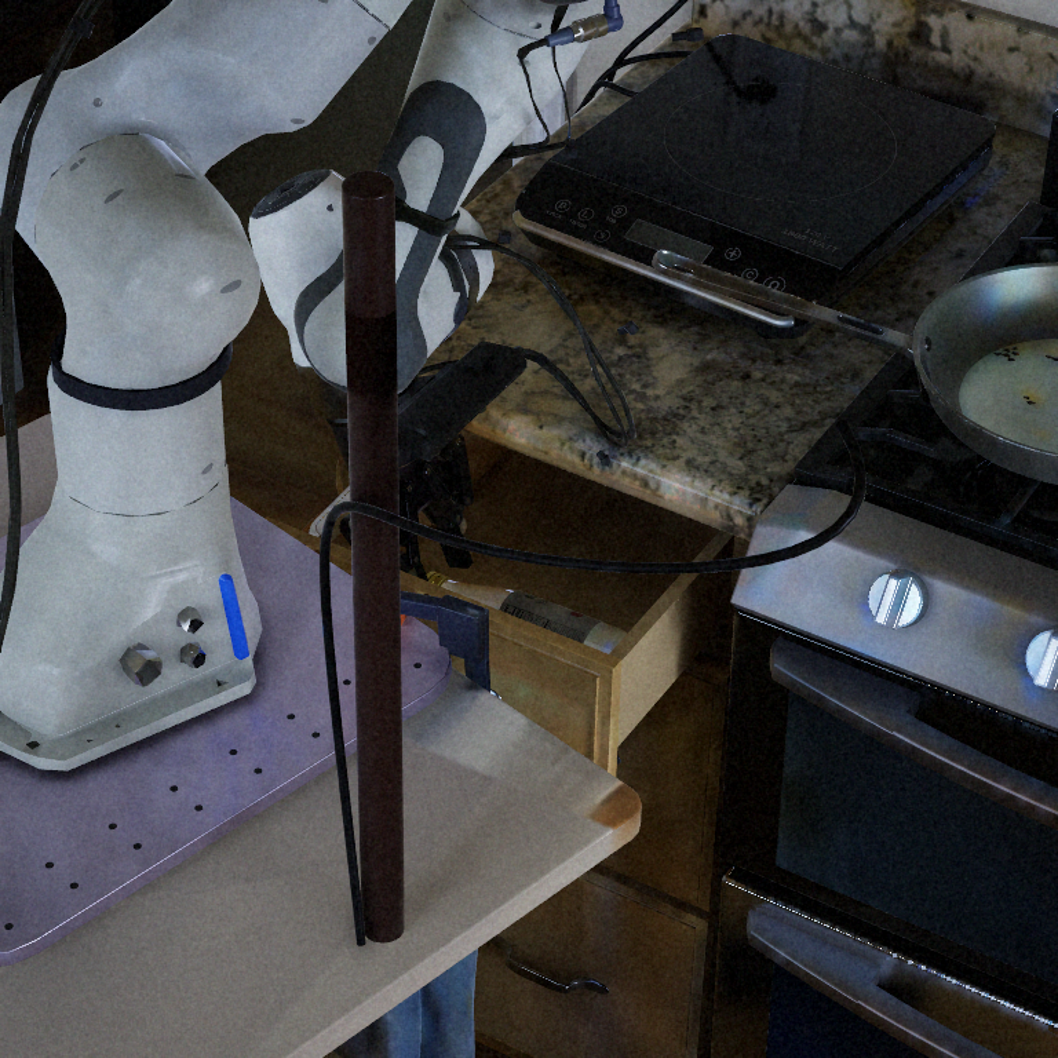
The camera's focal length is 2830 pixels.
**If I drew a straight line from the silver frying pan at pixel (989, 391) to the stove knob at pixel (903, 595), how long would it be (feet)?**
The actual distance between the silver frying pan at pixel (989, 391) and the stove knob at pixel (903, 595) is close to 0.8 feet.

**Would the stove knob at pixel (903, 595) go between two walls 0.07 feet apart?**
No.

